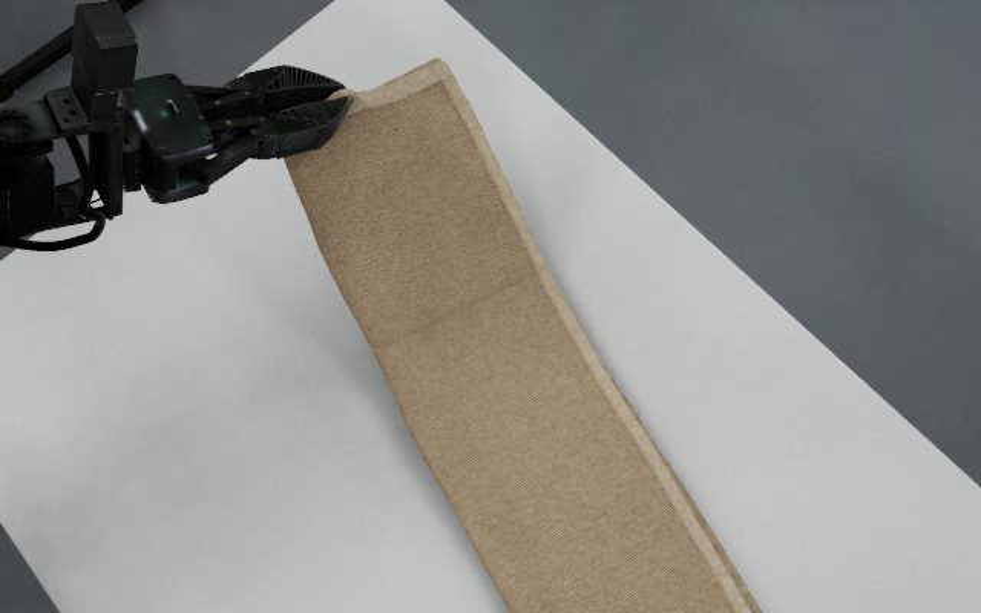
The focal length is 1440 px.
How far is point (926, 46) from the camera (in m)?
2.163
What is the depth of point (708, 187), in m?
2.128
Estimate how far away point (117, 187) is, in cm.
105.3
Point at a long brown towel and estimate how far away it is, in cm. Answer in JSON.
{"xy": [505, 388], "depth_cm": 115.7}
